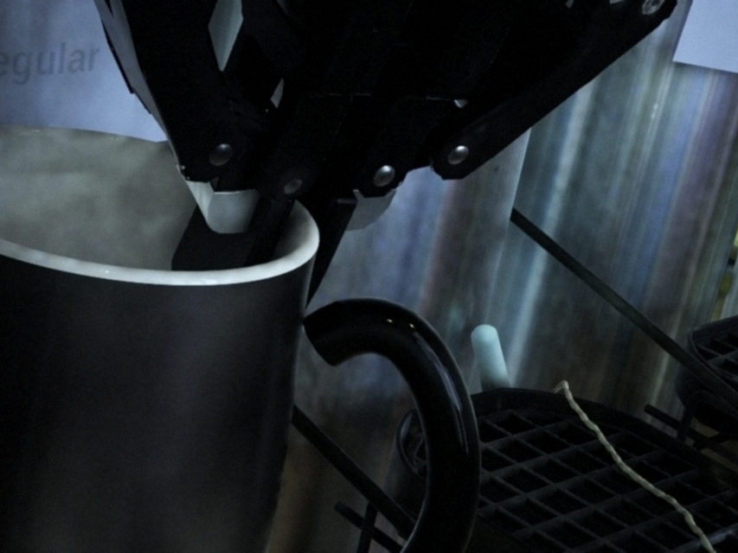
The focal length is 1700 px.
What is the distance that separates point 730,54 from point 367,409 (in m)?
0.20

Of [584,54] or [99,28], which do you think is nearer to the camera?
[584,54]

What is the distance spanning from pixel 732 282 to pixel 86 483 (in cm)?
53.5

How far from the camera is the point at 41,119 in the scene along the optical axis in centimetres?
39.6

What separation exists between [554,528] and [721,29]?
22.3 cm

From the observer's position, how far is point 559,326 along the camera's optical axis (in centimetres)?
65.5

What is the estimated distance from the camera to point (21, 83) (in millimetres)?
388

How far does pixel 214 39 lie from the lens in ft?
1.59

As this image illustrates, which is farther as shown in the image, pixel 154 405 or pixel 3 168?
pixel 3 168

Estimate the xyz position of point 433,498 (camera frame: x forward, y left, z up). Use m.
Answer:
(0.335, -0.013, -0.044)

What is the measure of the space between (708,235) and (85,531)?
1.343ft

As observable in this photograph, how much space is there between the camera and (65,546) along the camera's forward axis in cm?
30.2

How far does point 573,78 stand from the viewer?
0.34 meters

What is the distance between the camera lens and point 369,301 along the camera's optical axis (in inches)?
12.80

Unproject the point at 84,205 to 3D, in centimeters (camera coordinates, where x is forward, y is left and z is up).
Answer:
(36.3, 6.1, 1.5)

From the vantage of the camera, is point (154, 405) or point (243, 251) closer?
point (154, 405)

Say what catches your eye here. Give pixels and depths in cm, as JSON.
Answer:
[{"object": "drip tray grid", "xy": [582, 453], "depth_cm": 52.4}, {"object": "white string", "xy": [566, 388], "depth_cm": 54.4}, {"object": "marker", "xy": [490, 360], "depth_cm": 54.6}]

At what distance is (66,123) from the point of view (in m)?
0.40
